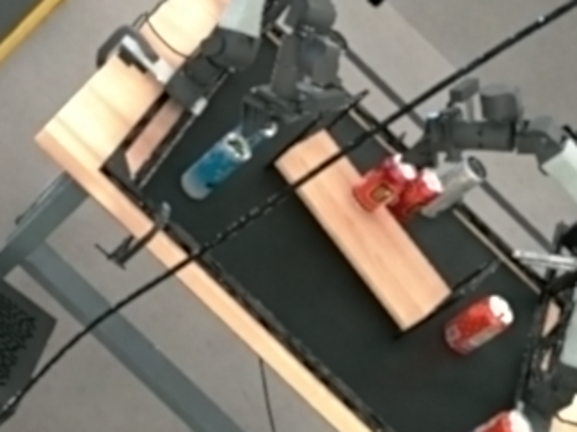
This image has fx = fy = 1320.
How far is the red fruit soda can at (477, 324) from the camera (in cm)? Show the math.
True size ≈ 12.8 cm
Opposite edges: (450, 343), (506, 305)
Apparent size = √((506 - 450)² + (343 - 305)²) = 68 px
Depth = focal length × true size / apparent size = 1320 × 12.8 / 68 = 248.5 cm
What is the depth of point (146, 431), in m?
3.103
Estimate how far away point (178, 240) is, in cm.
225.6
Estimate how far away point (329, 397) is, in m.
2.256
